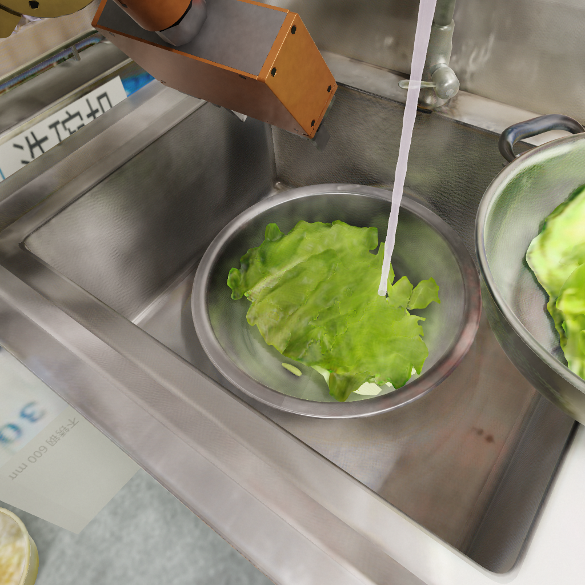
The range from the camera to the metal tap seen at (440,19) is 49.7cm.
The range from the camera to the spot at pixel (244,52) is 28.8cm.
The range from the camera to the spot at pixel (415,273) is 68.9cm.
The range from the camera to the spot at pixel (111,214) is 57.2cm.
